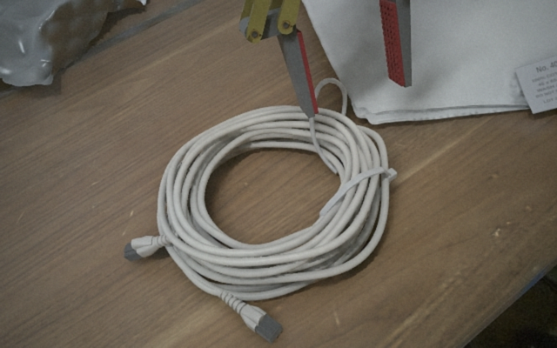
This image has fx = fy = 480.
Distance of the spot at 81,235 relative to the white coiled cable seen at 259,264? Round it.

0.17 metres

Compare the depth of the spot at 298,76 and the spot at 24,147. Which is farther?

the spot at 24,147

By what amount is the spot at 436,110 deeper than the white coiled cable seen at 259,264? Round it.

0.11 metres

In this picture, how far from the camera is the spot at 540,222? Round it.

0.33 metres

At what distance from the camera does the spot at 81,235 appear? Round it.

0.38 metres

